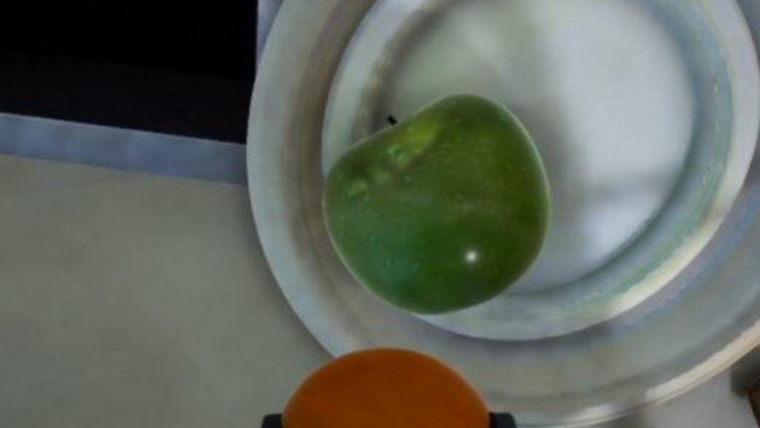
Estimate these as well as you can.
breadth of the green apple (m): 0.07
